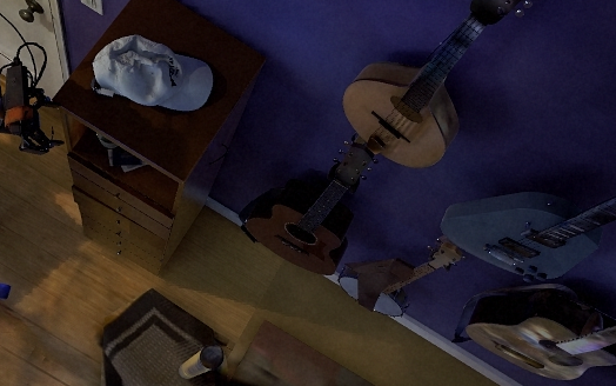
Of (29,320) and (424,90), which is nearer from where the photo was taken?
(424,90)

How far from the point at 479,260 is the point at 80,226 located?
171.2 centimetres

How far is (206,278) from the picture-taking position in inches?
124.62

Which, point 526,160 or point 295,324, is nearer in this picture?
point 526,160

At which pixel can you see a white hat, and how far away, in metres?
(125, 70), 1.676 metres

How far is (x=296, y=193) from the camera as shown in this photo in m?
2.317

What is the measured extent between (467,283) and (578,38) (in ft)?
4.571

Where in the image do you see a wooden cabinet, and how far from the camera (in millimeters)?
(167, 22), 1831 millimeters

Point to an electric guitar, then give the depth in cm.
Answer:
(549, 226), 159.1 cm

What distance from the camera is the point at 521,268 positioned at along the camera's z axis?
6.113 feet

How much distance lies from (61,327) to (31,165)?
0.717m

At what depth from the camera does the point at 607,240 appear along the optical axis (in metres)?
1.852

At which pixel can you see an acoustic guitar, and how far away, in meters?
(314, 225), 2.299 meters

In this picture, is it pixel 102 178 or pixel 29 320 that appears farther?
pixel 29 320

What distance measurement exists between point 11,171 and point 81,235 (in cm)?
41.2

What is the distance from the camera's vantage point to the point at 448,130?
1.562 m

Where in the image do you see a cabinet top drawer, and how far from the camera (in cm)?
(96, 174), 208.8 cm

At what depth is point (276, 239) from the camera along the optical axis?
256.6 centimetres

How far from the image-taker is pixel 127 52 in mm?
1719

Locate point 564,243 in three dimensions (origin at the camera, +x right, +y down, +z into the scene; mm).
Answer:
(583, 114, 1636)

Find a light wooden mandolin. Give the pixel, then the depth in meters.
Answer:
(395, 124), 1.614 meters

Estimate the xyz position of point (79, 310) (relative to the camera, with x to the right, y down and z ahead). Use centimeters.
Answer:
(-95.7, 48.9, 300.1)

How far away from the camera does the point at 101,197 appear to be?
2298 millimetres
